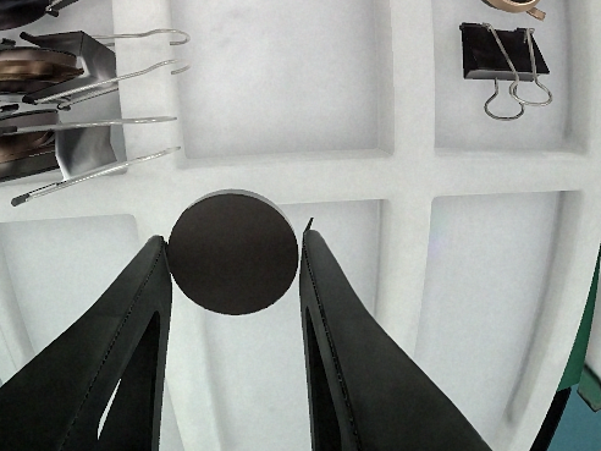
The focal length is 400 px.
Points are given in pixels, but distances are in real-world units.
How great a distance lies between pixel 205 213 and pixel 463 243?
0.148 metres

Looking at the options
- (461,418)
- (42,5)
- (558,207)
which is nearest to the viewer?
(461,418)

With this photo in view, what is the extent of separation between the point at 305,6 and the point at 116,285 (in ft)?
0.456

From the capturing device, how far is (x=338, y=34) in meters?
0.161

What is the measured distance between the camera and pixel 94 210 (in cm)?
15.4

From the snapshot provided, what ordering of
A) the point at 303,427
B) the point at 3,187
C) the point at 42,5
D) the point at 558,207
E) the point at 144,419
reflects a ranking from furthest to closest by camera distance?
1. the point at 303,427
2. the point at 558,207
3. the point at 3,187
4. the point at 42,5
5. the point at 144,419

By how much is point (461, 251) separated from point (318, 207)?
8.0 centimetres

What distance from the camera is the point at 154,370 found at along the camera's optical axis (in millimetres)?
88

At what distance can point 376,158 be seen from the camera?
0.159 metres

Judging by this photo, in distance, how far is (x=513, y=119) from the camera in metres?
0.173

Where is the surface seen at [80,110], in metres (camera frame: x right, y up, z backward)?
(-0.100, 0.052, -0.160)

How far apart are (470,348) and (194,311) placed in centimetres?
16.1

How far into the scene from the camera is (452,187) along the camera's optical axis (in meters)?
0.165

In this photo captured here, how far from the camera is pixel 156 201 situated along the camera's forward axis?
0.155m

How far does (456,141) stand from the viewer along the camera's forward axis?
0.593 feet

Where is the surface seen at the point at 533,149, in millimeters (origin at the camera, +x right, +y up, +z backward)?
(117, 36, -178)

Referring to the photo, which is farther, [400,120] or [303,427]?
[303,427]

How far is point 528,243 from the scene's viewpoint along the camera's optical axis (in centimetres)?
20.2

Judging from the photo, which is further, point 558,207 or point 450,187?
point 558,207

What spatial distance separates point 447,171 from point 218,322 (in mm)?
132

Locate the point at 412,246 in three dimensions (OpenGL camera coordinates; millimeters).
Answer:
(49, -9, -172)

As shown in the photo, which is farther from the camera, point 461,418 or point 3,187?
point 3,187

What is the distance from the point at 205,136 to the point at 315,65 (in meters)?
0.057
